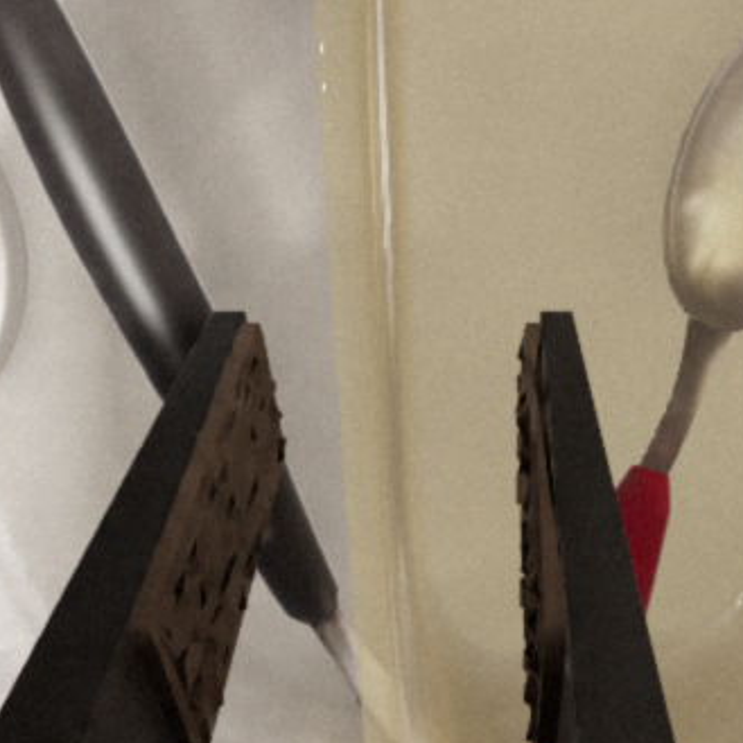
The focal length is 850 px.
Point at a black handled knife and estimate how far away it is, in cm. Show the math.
Pixel: (141, 285)
Opposite edges: (49, 198), (137, 155)
Size in the image = sqrt((137 - 49)^2 + (198 - 155)^2) = 98 px
Actual size ≈ 1.3 cm
Distance from the camera = focal length * actual size / size in the image = 850 * 1.3 / 98 = 11.3 cm
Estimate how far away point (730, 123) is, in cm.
14.4
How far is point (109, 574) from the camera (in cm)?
7.8
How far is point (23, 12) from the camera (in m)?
0.113
